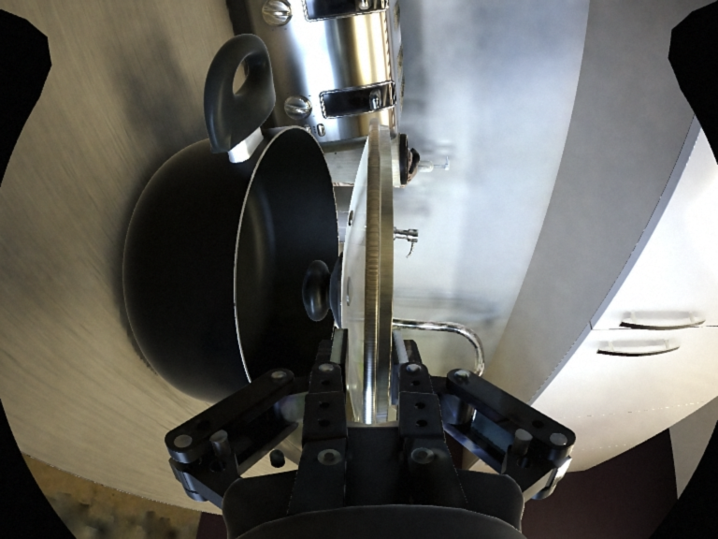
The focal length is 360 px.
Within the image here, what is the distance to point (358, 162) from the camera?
0.493 m

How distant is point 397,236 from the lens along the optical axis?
0.701 meters

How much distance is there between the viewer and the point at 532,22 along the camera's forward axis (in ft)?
1.509

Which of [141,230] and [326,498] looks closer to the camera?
[326,498]

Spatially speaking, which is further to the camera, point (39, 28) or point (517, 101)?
point (517, 101)

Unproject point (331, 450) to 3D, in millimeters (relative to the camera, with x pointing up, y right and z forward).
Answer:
(-50, -8, 91)

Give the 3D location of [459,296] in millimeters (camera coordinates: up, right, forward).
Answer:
(-80, 300, 1050)

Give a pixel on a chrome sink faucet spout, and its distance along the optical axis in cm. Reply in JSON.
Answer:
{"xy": [409, 322], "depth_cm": 94.3}

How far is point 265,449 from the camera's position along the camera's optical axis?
4.85 inches

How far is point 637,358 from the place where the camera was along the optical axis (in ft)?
1.854

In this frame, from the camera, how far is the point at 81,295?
183 millimetres

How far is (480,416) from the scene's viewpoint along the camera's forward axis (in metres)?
0.125

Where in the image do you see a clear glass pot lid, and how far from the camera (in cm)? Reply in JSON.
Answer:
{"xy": [366, 323], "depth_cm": 14.5}

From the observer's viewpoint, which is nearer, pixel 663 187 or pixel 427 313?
pixel 663 187

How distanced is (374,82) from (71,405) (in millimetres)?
412

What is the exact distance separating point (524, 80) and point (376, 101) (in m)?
0.366

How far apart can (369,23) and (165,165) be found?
0.827 feet

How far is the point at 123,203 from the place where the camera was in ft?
0.714

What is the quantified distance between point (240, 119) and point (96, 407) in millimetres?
209
